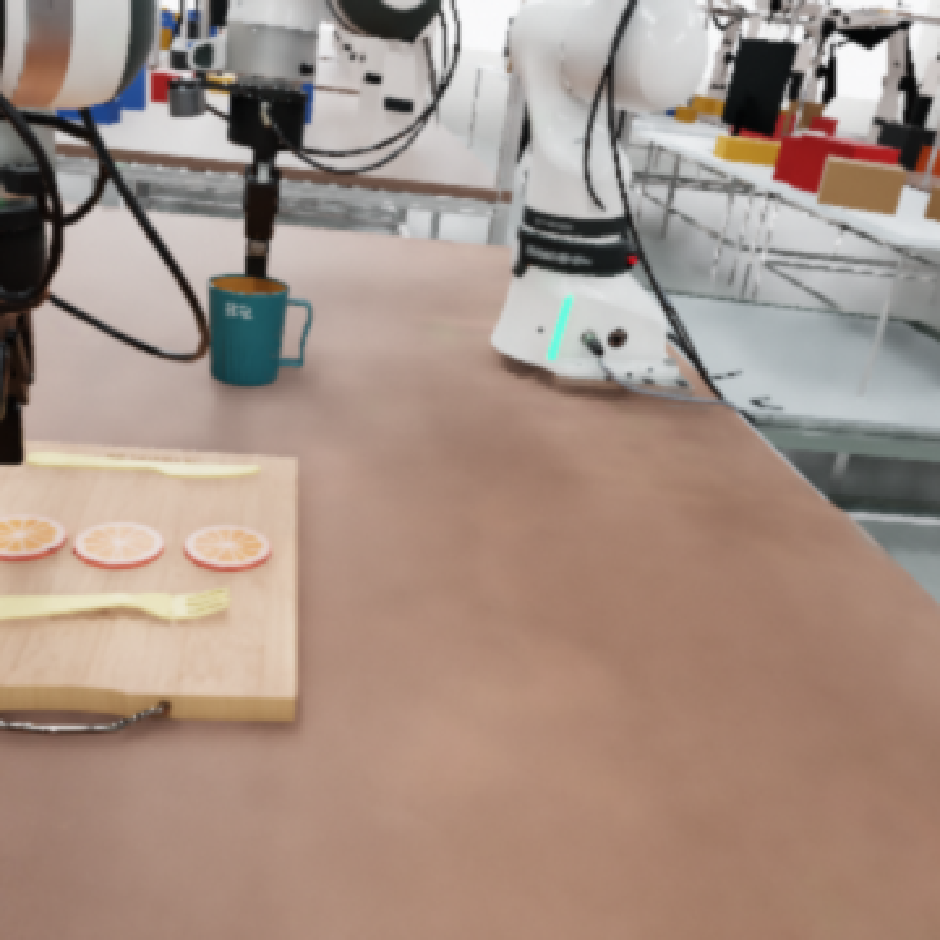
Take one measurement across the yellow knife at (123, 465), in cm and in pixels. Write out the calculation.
Real size: about 17.1 cm
Edges: (26, 459), (255, 474)
Size in the image = sqrt((255 - 26)^2 + (474 - 459)^2) = 229 px
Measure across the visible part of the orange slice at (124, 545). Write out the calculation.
Real size: about 5.8 cm
Edges: (73, 545), (164, 545)
Size in the image = 164 - 73 = 91 px
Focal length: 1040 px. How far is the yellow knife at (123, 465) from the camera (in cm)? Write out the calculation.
Distance = focal length * real size / size in the image = 1040 * 17.1 / 229 = 77.7 cm
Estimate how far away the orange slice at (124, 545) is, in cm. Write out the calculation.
Distance = focal length * real size / size in the image = 1040 * 5.8 / 91 = 66.3 cm
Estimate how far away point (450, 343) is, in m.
1.28
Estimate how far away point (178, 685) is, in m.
0.56
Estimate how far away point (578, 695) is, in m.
0.63
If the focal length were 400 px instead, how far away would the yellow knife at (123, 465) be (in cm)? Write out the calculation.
Distance = focal length * real size / size in the image = 400 * 17.1 / 229 = 29.9 cm
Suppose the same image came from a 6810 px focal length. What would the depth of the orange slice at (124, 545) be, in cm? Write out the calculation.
Distance = focal length * real size / size in the image = 6810 * 5.8 / 91 = 434.0 cm
